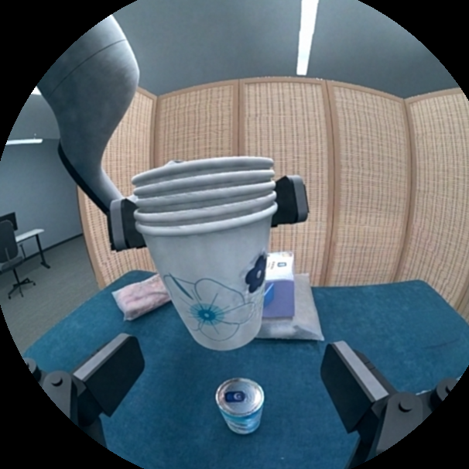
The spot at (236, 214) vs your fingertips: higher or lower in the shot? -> higher
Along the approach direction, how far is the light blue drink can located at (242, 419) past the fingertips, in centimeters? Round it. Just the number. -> 5
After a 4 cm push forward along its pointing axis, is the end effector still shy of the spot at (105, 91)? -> no
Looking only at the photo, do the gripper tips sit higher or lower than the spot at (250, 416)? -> higher
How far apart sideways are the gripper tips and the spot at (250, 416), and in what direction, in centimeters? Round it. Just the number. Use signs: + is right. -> 1
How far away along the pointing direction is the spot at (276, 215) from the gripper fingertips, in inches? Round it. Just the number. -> 1
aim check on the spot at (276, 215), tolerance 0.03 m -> no
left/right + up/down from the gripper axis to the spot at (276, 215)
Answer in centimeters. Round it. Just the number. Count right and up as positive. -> [2, 6]
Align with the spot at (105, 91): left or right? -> left
